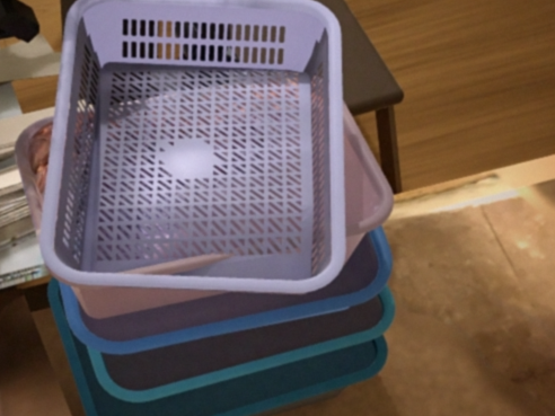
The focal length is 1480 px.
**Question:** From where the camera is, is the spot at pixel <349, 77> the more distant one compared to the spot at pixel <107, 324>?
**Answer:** Yes

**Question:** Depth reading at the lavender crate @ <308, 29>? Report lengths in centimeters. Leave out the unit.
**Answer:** 189

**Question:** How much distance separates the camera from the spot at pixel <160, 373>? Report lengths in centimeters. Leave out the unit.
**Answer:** 193

